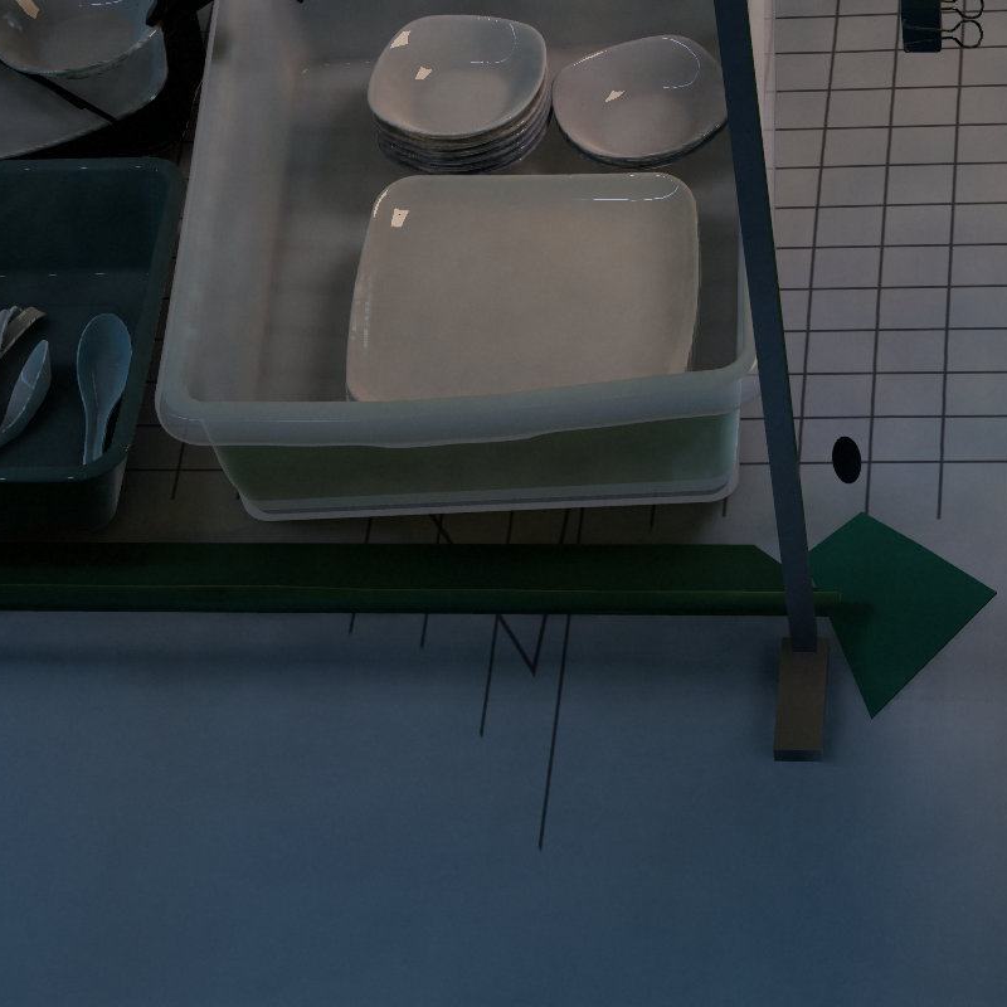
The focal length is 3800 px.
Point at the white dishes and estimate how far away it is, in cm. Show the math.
Position in the image: (478, 63)
Edge pixels: (370, 77), (543, 77)
Size in pixels = 543 - 370 = 173 px
Real size ≈ 12.8 cm
Depth = focal length * real size / size in pixels = 3800 * 12.8 / 173 = 281.2 cm
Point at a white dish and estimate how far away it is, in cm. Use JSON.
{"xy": [641, 88], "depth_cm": 278.9}
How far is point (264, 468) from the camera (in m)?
2.535
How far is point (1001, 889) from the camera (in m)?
2.317
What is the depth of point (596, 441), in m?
2.493
